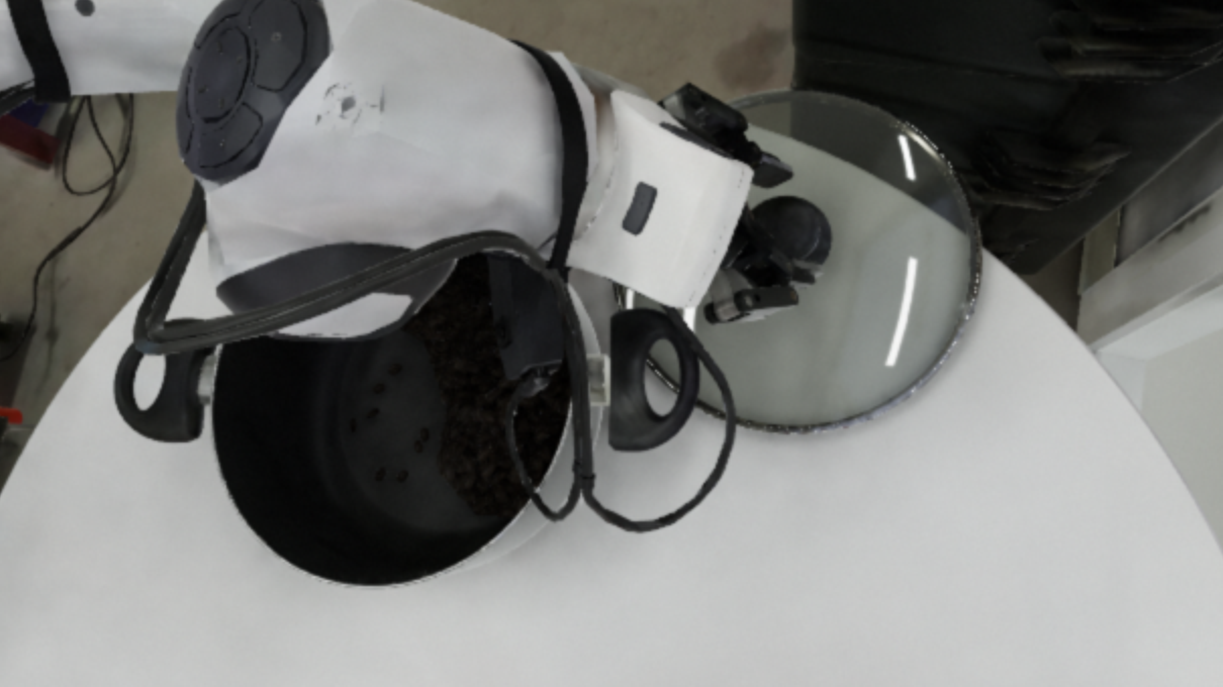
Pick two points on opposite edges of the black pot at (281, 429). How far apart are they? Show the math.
True span ≈ 17.6 cm
Opposite edges: (250, 531), (421, 341)
Apparent span = √((421 - 250)² + (531 - 341)²) = 256 px
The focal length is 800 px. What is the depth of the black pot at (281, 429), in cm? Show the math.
Distance = focal length × true span / apparent span = 800 × 17.6 / 256 = 55.0 cm
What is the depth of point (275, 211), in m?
0.274
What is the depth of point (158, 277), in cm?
30.2
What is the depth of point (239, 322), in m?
0.251
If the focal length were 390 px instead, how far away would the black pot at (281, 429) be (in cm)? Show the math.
Distance = focal length × true span / apparent span = 390 × 17.6 / 256 = 26.8 cm
